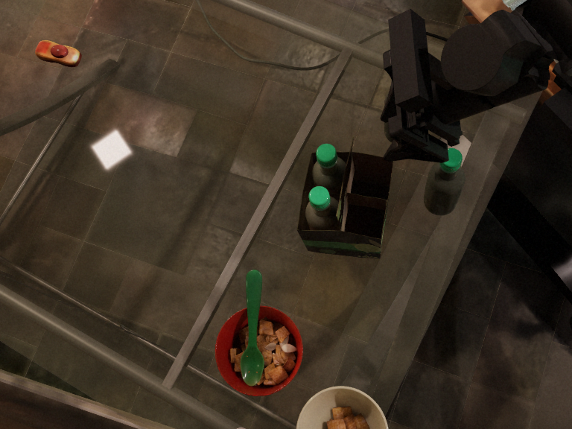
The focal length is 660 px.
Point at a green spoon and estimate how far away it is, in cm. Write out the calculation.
Position in the image: (258, 364)
Opposite edges: (252, 269), (252, 386)
Span in pixels = 386 - 269 = 117 px
True span ≈ 15.9 cm
Depth = focal length × true span / span in pixels = 660 × 15.9 / 117 = 89.7 cm
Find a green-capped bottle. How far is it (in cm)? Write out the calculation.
Position in the image: (445, 191)
Opposite edges: (425, 185), (461, 192)
Span in pixels = √((461 - 425)² + (192 - 185)²) = 37 px
True span ≈ 4.9 cm
Depth = focal length × true span / span in pixels = 660 × 4.9 / 37 = 87.4 cm
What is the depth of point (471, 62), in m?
0.569
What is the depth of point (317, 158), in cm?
82.1
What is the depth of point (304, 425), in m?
0.849
